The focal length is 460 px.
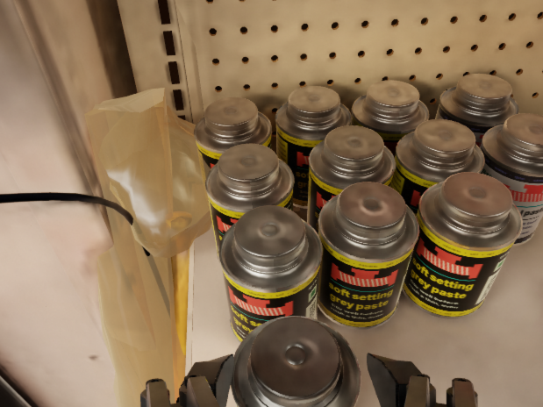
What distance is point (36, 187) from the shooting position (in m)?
0.341

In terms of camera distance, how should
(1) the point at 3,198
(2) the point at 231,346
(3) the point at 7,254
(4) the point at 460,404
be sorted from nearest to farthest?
(4) the point at 460,404
(1) the point at 3,198
(2) the point at 231,346
(3) the point at 7,254

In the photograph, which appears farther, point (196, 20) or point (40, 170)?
point (196, 20)

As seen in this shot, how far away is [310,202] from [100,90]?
20.2cm

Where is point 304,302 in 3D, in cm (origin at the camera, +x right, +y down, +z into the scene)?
(2.1, 6.4, 29.2)

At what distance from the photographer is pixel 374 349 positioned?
32.6 centimetres

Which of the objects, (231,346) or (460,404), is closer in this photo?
(460,404)

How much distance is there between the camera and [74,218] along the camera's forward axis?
1.209ft

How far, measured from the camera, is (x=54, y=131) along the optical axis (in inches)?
12.36

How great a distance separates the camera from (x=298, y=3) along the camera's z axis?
1.228 ft

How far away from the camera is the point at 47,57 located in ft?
0.966

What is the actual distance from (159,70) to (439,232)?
26.4cm

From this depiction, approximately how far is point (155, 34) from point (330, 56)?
0.152m

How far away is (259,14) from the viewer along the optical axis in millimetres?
377

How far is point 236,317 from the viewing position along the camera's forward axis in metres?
0.310

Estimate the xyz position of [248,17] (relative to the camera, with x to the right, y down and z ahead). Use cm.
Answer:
(-1.9, -15.2, 37.8)

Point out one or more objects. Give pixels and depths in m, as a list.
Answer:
- dark label can (389, 228): 0.281 m

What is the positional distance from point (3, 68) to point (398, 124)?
292 millimetres
